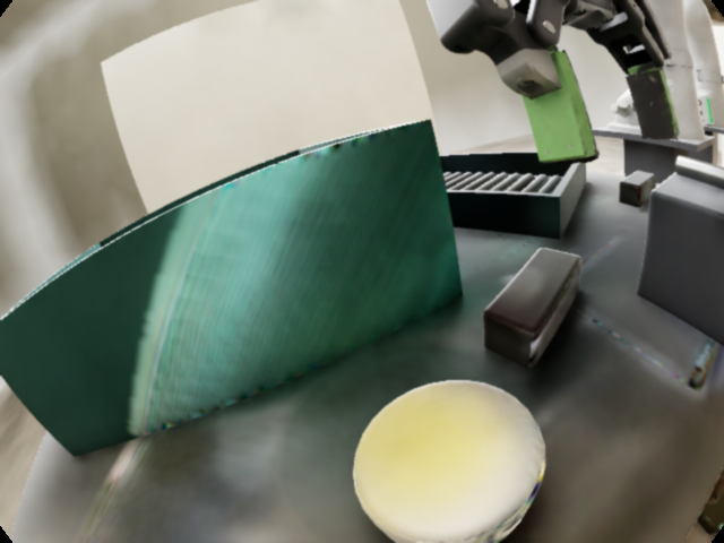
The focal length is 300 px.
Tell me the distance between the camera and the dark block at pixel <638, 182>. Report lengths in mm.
229
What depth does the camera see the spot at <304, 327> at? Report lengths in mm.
169
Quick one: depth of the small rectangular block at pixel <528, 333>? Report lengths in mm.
126
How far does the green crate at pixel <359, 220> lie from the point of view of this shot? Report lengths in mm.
159
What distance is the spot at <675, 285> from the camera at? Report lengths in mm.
110
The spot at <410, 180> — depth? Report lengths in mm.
162
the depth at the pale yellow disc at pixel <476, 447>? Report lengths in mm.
82
